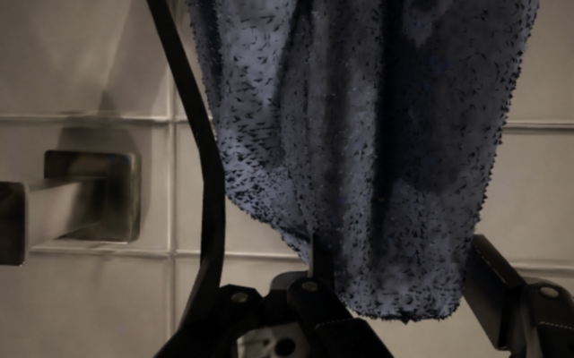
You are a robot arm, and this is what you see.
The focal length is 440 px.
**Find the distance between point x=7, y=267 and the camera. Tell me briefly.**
It's 25.4cm away.

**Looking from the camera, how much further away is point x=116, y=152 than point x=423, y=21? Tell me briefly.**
Close to 11.0cm.

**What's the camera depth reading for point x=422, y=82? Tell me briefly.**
12.8cm or so.

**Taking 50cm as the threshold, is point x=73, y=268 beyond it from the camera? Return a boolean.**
False

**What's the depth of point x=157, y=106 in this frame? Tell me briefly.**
Depth: 24.0cm.

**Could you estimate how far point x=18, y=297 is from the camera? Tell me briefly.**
Depth: 25.5cm.

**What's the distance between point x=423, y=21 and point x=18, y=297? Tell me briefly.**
About 26.0cm, straight-line.

